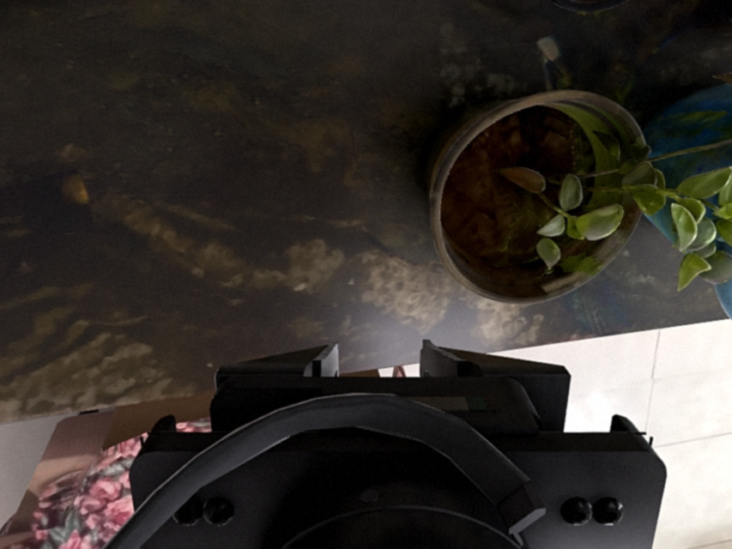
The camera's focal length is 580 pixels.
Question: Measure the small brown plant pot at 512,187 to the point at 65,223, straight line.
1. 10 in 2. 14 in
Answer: 1.

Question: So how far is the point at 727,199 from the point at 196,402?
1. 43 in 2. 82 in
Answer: 1.

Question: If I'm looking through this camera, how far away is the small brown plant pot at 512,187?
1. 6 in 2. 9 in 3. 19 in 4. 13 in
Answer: 4.

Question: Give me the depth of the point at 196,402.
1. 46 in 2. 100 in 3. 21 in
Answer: 1.

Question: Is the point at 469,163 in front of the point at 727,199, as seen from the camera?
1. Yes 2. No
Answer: 2.

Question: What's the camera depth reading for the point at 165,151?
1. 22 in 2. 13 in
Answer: 2.

